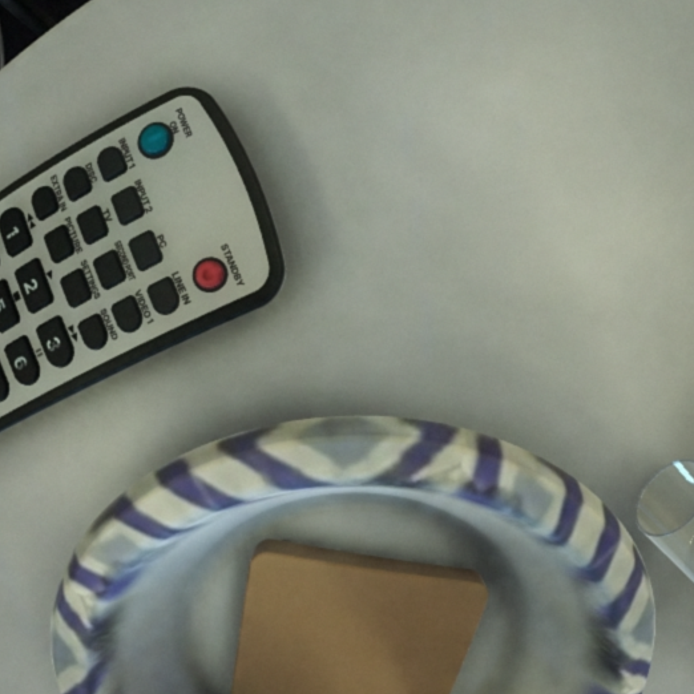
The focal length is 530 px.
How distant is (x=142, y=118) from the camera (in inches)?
3.81

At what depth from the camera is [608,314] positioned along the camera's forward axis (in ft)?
0.41

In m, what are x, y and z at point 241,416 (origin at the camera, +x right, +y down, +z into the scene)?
(-0.026, 0.017, 0.125)

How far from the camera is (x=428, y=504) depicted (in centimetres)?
12.3

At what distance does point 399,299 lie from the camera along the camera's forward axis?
124 mm

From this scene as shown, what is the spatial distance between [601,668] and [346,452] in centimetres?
8.9

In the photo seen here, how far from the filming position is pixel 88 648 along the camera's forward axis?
9.3 cm

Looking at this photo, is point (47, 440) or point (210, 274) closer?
point (210, 274)

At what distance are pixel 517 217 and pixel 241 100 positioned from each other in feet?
0.24

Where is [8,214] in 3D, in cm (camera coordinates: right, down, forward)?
(-7.3, -3.1, 9.6)

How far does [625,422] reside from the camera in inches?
5.06

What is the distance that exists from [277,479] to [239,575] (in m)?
0.06

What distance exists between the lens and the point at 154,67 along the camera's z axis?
11.5cm

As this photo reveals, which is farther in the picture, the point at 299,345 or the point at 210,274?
the point at 299,345

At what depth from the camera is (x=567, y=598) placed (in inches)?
4.29

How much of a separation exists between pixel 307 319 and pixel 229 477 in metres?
0.05

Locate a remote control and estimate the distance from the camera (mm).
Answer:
(80, 230), 97 mm

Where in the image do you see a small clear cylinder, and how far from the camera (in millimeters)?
[680, 508], 130 millimeters
